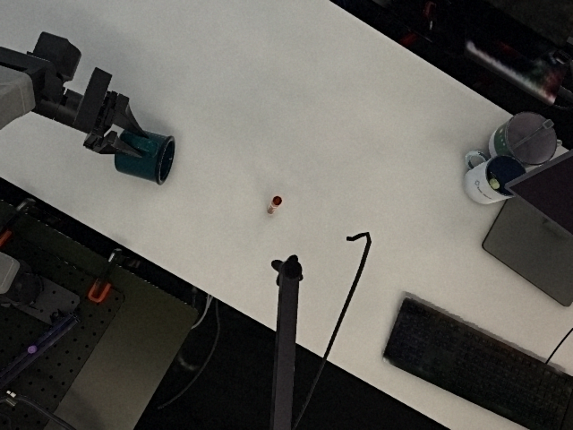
How far is the black keyboard seen at (536, 384) from me, looking through this camera? Report lengths in centimeters. No need to be exact. ~96 centimeters.
The surface at (515, 47) or the surface at (62, 301): which one is nearer the camera? The surface at (62, 301).
When you look at this picture and think about how far things are from the camera, which would you say is nearer, the surface at (483, 282) or the surface at (1, 182)? The surface at (483, 282).
How far back from the lens is the surface at (157, 9)? Report lengths in centimeters. No need to be exact. ~97 centimeters.
Give me the depth of the surface at (58, 140). Report lengths in centimeters. No need to be exact. ~89 centimeters.
Checking: how far is the surface at (560, 308) from my camera right now? Report lengths in centimeters. No need to be exact. ~103 centimeters.
Find the distance between the black keyboard seen at (536, 384) and the surface at (62, 301). Report lengths in centimeters. No need to be exact. ~104 centimeters.
